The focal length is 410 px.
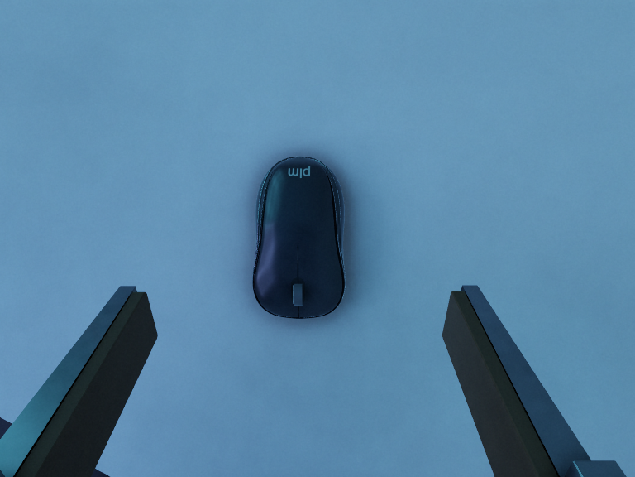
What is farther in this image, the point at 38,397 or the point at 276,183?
the point at 276,183

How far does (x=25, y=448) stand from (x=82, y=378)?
0.014 metres

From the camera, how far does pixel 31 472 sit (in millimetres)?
61

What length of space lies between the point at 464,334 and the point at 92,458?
0.257 ft

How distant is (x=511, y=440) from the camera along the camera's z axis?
68mm

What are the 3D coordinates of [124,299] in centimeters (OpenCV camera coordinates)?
(-4.5, 1.4, 9.5)

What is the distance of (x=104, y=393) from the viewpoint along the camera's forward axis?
8.0 cm

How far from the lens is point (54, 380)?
75 mm

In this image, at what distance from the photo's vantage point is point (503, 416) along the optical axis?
0.235 feet

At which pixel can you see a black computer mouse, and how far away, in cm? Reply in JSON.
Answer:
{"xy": [293, 224], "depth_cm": 23.3}

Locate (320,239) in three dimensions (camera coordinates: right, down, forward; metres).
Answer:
(0.002, 0.001, 0.236)

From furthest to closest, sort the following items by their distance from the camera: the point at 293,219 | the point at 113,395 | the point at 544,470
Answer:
the point at 293,219, the point at 113,395, the point at 544,470

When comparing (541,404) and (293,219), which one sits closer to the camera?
(541,404)

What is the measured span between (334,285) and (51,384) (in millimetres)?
182

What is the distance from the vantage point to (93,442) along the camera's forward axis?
0.249 ft

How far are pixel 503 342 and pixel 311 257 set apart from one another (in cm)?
16.0

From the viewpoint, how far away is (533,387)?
74 mm

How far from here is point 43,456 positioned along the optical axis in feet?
0.206
